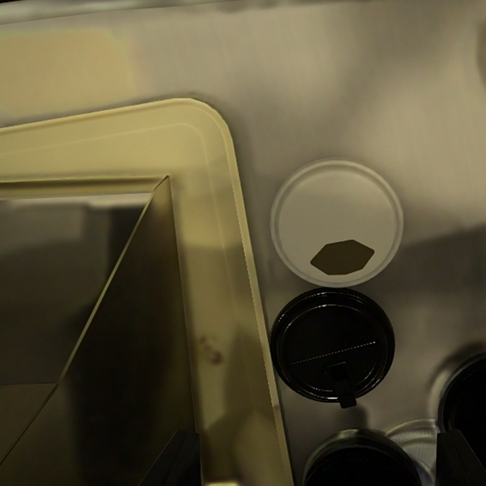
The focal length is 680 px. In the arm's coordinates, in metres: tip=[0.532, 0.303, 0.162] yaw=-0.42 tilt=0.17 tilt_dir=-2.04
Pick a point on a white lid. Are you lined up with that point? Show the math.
White lid: pixel (336, 228)
Going straight down, the gripper lands at: (325, 230)
Offset right in the image ≈ 0.008 m
Offset up in the image ≈ 0.001 m
Image right, in the arm's axes = (cos(yaw), sin(yaw)) = (cos(-0.42), sin(-0.42)) = (0.913, -0.408)
Image up, in the arm's axes = (-sin(yaw), cos(yaw)) = (0.408, 0.913)
Move = offset right × image right + offset up × image up = 0.008 × (0.913, -0.408) + 0.001 × (0.408, 0.913) = (0.008, -0.002) m
New position = tip + move = (0.532, 0.303) + (0.008, -0.002) = (0.540, 0.301) m
Distance to move = √(0.008² + (-0.002)²) = 0.008 m
Lined up (within 0.02 m)? 0.008 < 0.02, so yes
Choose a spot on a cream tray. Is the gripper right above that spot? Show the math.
Cream tray: pixel (212, 296)
Going straight down, the gripper lands at: (325, 230)
Offset right in the image ≈ -0.076 m
Offset up in the image ≈ -0.047 m
Image right, in the arm's axes = (cos(yaw), sin(yaw)) = (cos(-0.42), sin(-0.42)) = (0.913, -0.408)
Image up, in the arm's axes = (-sin(yaw), cos(yaw)) = (0.408, 0.913)
Move = offset right × image right + offset up × image up = -0.076 × (0.913, -0.408) + (-0.047) × (0.408, 0.913) = (-0.089, -0.012) m
New position = tip + move = (0.532, 0.303) + (-0.089, -0.012) = (0.443, 0.291) m
Distance to move = √((-0.089)² + (-0.012)²) = 0.090 m
Lined up (within 0.02 m)? 0.090 ≥ 0.02, so no
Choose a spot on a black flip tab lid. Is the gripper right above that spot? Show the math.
Black flip tab lid: pixel (309, 330)
Going straight down, the gripper lands at: (325, 230)
Offset right in the image ≈ -0.010 m
Offset up in the image ≈ -0.075 m
Image right, in the arm's axes = (cos(yaw), sin(yaw)) = (cos(-0.42), sin(-0.42)) = (0.913, -0.408)
Image up, in the arm's axes = (-sin(yaw), cos(yaw)) = (0.408, 0.913)
Move = offset right × image right + offset up × image up = -0.010 × (0.913, -0.408) + (-0.075) × (0.408, 0.913) = (-0.040, -0.064) m
New position = tip + move = (0.532, 0.303) + (-0.040, -0.064) = (0.492, 0.239) m
Distance to move = √((-0.040)² + (-0.064)²) = 0.075 m
Lined up (within 0.02 m)? 0.075 ≥ 0.02, so no
